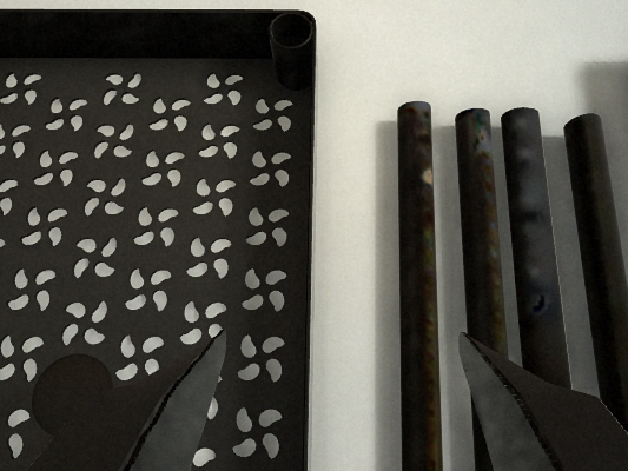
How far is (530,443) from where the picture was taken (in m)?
0.065

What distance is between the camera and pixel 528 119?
0.801 ft

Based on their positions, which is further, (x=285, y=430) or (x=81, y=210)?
(x=81, y=210)

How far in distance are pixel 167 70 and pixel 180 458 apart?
0.246 metres

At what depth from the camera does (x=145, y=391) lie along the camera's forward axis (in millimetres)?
75

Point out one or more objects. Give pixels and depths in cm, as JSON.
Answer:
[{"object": "black pole", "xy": [528, 144], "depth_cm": 24.0}]

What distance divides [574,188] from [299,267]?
0.461 ft

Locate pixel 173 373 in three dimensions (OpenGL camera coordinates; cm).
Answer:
(-2.2, -2.2, -8.2)

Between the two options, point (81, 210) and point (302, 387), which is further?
point (81, 210)

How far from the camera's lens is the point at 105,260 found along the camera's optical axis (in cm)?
24.9

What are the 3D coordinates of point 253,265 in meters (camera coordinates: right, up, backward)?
(-0.029, -0.014, -0.245)

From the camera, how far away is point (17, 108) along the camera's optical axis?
0.279 meters

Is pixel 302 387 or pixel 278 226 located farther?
pixel 278 226

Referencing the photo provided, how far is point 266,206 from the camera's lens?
254 mm

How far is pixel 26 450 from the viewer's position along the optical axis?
225 millimetres

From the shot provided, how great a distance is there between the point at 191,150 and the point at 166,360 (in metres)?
0.107

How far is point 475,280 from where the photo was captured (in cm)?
22.5

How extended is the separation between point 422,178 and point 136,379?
161mm
